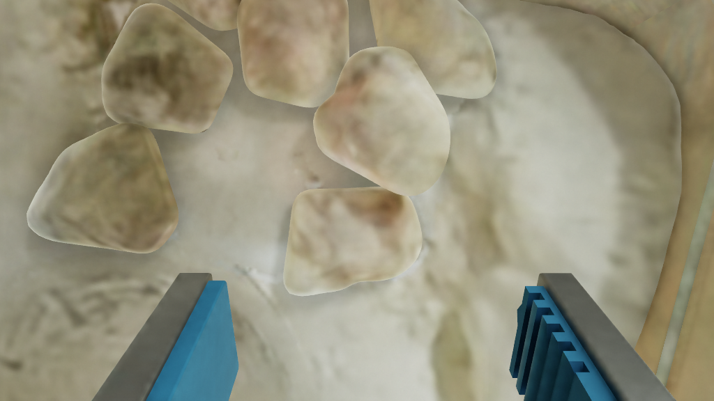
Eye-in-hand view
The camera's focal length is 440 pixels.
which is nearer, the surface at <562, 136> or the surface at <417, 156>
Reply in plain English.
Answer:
In the depth comparison of the surface at <562, 136> and the surface at <417, 156>, the closer one is the surface at <417, 156>.
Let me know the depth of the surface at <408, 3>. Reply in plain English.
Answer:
The surface at <408, 3> is at a depth of 6.3 in.
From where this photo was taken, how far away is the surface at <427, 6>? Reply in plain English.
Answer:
In camera coordinates, the surface at <427, 6> has a depth of 6.3 in.
